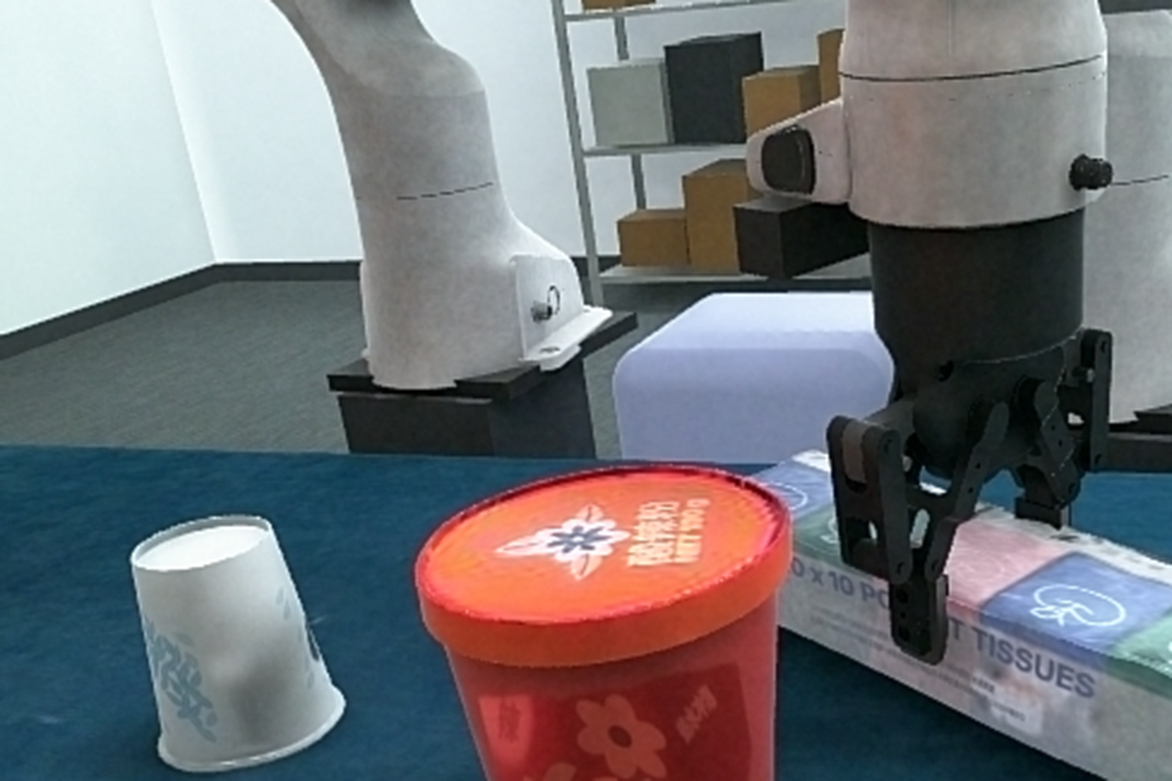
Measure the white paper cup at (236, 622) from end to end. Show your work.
Actual span ≈ 10.4 cm
Edge pixels: (221, 517), (257, 763)
Span in the image = √((257 - 221)² + (763 - 517)²) = 249 px
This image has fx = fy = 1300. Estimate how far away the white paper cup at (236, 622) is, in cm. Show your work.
Depth = focal length · actual span / span in the image = 1300 · 10.4 / 249 = 54.3 cm
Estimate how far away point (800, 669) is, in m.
0.56
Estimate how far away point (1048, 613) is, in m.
0.46
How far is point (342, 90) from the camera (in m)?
0.93
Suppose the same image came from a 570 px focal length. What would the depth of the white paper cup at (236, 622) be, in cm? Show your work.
Depth = focal length · actual span / span in the image = 570 · 10.4 / 249 = 23.8 cm
